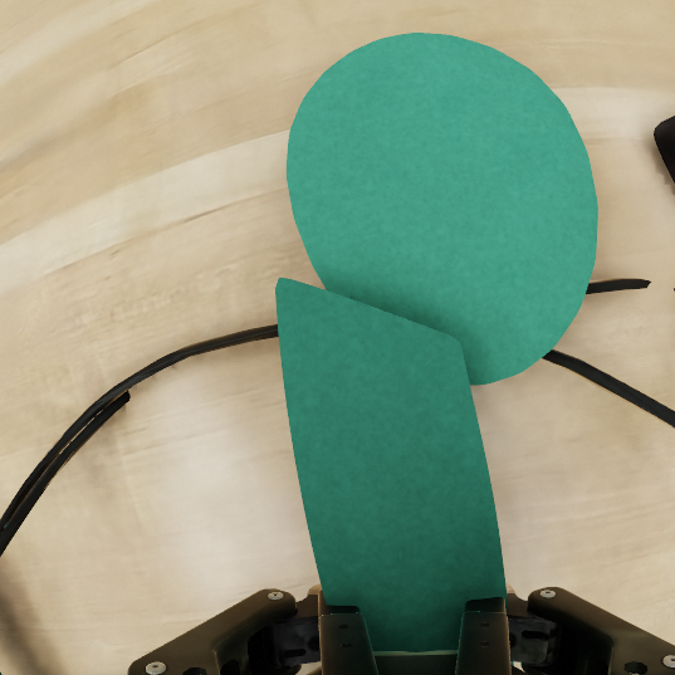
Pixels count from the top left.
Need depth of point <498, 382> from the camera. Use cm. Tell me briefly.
It's about 18.9 cm away.
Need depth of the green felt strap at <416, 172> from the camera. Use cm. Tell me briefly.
It's about 16.0 cm away.
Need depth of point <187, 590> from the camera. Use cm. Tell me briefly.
It's about 20.4 cm away.
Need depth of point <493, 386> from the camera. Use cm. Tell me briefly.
It's about 18.9 cm away.
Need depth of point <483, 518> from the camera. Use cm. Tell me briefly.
It's about 12.7 cm away.
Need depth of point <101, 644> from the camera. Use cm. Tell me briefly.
It's about 21.0 cm away.
